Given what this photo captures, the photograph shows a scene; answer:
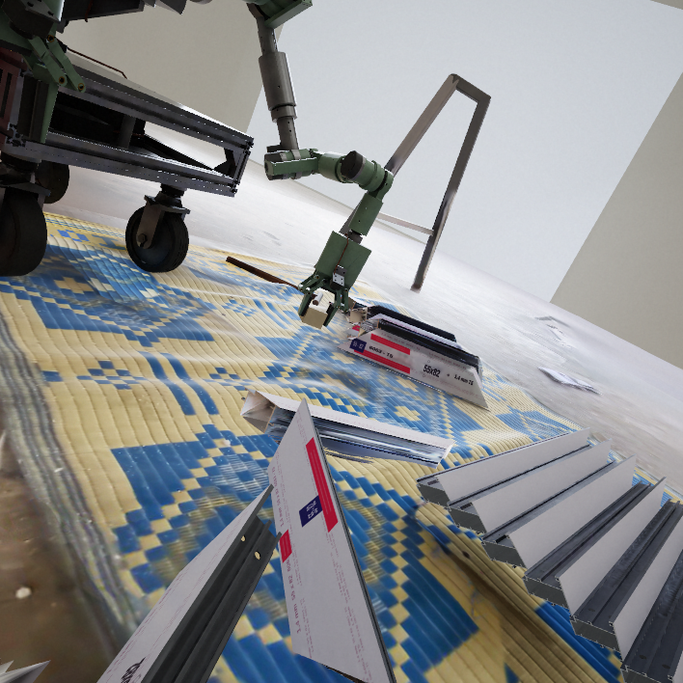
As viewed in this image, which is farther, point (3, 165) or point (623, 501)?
point (623, 501)

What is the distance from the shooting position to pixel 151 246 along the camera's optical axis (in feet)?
3.64

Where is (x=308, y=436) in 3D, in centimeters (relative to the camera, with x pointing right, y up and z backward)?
(-4.3, -12.2, -65.9)

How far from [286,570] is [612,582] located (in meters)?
0.46

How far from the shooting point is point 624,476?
3.482 feet

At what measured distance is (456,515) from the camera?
0.73 meters

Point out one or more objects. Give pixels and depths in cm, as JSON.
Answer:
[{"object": "aluminium profile", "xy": [309, 528], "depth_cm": 54.0}]

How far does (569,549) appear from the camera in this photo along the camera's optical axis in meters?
0.72

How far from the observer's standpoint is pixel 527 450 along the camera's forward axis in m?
0.92

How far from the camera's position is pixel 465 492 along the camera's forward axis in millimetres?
748

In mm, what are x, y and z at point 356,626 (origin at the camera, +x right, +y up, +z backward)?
(12, -234, -422)

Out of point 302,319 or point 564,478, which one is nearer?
point 564,478

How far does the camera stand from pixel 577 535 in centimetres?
77.6

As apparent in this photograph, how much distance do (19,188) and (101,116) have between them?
37.9 centimetres

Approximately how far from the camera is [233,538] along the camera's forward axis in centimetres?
43.8

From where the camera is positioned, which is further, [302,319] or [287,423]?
[302,319]

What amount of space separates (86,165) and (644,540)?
3.559ft

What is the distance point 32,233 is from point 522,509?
86.6 cm
